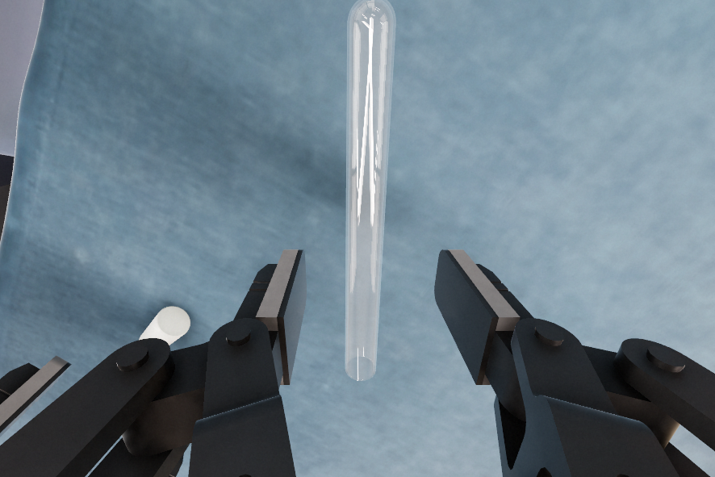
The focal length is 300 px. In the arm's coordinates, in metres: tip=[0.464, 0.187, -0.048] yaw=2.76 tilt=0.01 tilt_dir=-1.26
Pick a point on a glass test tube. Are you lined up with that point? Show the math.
Glass test tube: at (361, 246)
Where the gripper would land: (364, 229)
Gap right in the image ≈ -0.001 m
Gap up in the image ≈ -0.009 m
Image right, in the arm's axes = (cos(yaw), sin(yaw)) = (cos(2.76), sin(2.76)) = (-0.928, 0.372)
Image up, in the arm's axes = (-sin(yaw), cos(yaw)) = (-0.372, -0.928)
Move = gap right × image right + gap up × image up = -0.001 × (-0.928, 0.372) + (-0.009) × (-0.372, -0.928) = (0.004, 0.008) m
New position = tip + move = (0.464, 0.187) + (0.004, 0.008) = (0.468, 0.195) m
Distance to move = √(0.004² + 0.008²) = 0.009 m
Lined up (within 0.02 m)? 0.009 < 0.02, so yes
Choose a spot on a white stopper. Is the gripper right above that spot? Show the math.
White stopper: at (179, 324)
Where the gripper would land: (364, 229)
Gap right in the image ≈ -0.108 m
Gap up in the image ≈ -0.066 m
Image right, in the arm's axes = (cos(yaw), sin(yaw)) = (cos(2.76), sin(2.76)) = (-0.928, 0.372)
Image up, in the arm's axes = (-sin(yaw), cos(yaw)) = (-0.372, -0.928)
Move = gap right × image right + gap up × image up = -0.108 × (-0.928, 0.372) + (-0.066) × (-0.372, -0.928) = (0.125, 0.021) m
New position = tip + move = (0.464, 0.187) + (0.125, 0.021) = (0.589, 0.208) m
Distance to move = √(0.125² + 0.021²) = 0.127 m
Lined up (within 0.02 m)? 0.127 ≥ 0.02, so no
